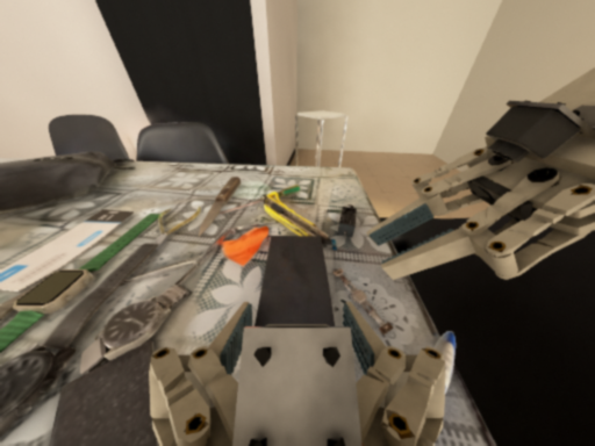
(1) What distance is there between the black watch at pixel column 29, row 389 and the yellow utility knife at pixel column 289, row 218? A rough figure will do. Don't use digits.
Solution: twenty-eight centimetres
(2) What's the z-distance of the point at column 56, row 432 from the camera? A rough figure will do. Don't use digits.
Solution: twelve centimetres
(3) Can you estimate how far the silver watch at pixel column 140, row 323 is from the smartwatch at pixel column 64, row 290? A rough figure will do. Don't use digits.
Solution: eleven centimetres
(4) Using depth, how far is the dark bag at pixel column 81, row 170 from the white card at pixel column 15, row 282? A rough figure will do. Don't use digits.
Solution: twenty-five centimetres
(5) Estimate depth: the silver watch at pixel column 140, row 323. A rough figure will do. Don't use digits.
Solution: sixteen centimetres
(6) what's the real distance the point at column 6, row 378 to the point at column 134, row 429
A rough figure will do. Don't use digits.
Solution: eleven centimetres
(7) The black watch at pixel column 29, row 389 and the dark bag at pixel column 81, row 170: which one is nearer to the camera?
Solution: the black watch
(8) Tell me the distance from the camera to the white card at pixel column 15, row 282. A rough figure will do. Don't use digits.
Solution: twenty-one centimetres
